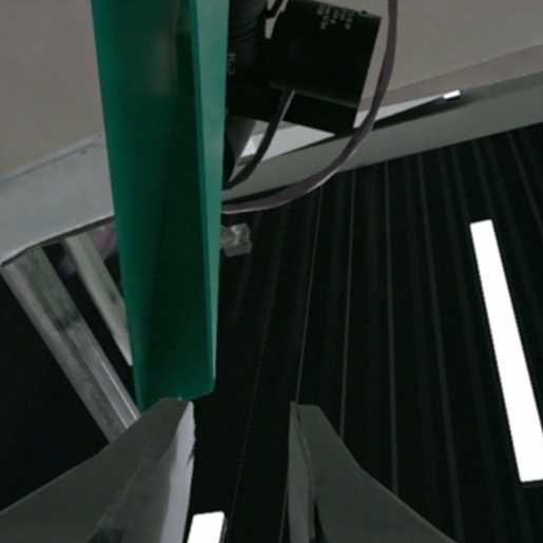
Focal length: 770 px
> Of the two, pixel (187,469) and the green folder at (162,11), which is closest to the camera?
Pixel (187,469).
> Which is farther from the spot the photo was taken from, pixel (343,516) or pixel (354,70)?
Pixel (354,70).
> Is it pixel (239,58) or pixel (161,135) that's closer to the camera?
Pixel (161,135).
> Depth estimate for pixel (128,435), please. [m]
Approx. 0.119 metres.
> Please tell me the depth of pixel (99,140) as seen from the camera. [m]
Approx. 0.528 metres.
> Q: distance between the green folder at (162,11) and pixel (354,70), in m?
Approx. 0.275 metres.
